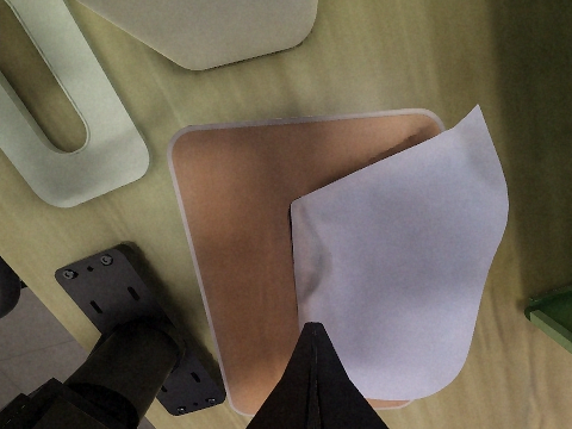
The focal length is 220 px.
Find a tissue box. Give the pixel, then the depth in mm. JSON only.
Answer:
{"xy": [174, 140], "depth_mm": 99}

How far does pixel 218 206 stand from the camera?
10.7cm

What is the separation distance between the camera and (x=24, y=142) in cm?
19.2

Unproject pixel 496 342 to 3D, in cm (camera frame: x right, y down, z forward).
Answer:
(23.0, 13.9, 21.7)

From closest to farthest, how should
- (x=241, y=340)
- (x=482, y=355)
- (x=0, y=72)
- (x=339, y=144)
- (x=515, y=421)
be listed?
(x=339, y=144), (x=241, y=340), (x=0, y=72), (x=482, y=355), (x=515, y=421)

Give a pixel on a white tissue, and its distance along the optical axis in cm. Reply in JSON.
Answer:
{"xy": [443, 232], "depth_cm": 8.1}

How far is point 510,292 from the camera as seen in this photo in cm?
19.8

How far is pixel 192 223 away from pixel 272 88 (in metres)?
0.118

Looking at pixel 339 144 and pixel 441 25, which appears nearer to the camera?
pixel 339 144

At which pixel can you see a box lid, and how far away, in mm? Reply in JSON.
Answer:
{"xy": [94, 101], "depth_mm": 178}

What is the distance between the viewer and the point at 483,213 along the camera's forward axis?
74 mm

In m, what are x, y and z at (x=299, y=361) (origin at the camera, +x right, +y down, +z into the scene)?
(0.005, 0.042, 0.063)

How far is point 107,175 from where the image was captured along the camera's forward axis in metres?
0.194

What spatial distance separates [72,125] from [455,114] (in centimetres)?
29.8

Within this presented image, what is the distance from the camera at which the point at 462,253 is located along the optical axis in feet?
0.266

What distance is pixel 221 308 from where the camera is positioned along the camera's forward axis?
124mm

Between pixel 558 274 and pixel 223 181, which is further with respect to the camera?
pixel 558 274

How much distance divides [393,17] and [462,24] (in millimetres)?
49

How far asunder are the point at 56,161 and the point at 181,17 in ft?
0.552

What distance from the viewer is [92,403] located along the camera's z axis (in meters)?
0.163
